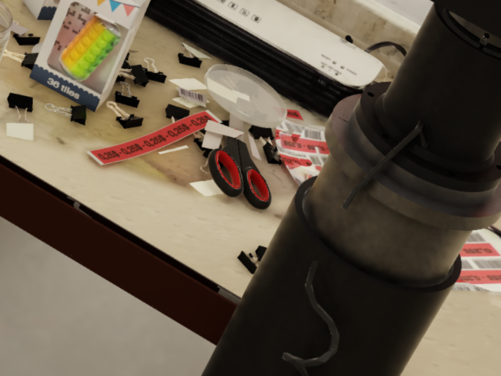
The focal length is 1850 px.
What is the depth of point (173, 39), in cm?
215.8
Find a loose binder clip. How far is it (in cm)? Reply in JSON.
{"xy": [15, 103], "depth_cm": 190.9}
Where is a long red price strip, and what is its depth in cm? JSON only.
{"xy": [165, 133], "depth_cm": 197.5}
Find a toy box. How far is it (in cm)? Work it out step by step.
Position in the image: (96, 5)
Endpoints: (53, 17), (128, 50)
Apparent size = √((128 - 53)² + (50 - 17)²) = 82 px
True size ≈ 8.5 cm
Distance = focal length × true size / apparent size = 1850 × 8.5 / 82 = 191.8 cm
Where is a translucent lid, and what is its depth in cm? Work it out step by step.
Position in the image: (270, 112)
Endpoints: (207, 72), (284, 119)
Apparent size = √((284 - 207)² + (119 - 72)²) = 90 px
True size ≈ 10.2 cm
Distance = focal length × true size / apparent size = 1850 × 10.2 / 90 = 209.7 cm
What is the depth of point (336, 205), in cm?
152.5
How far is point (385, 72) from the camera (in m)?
2.150
